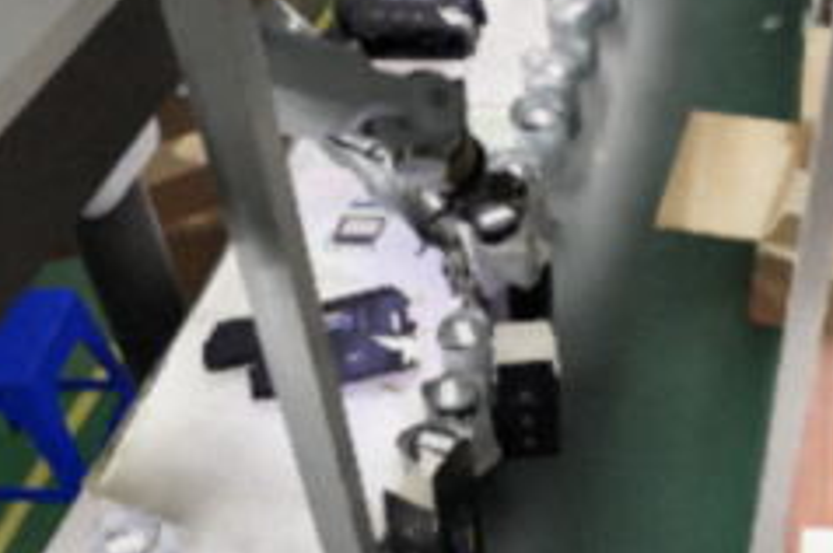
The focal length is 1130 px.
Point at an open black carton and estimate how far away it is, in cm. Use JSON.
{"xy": [523, 386], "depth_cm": 137.2}
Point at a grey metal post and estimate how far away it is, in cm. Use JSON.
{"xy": [239, 141], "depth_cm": 89.7}
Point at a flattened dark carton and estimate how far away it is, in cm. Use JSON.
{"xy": [362, 344], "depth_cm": 158.2}
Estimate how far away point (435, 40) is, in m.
2.136
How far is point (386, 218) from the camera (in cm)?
183.2
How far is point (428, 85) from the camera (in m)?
1.135
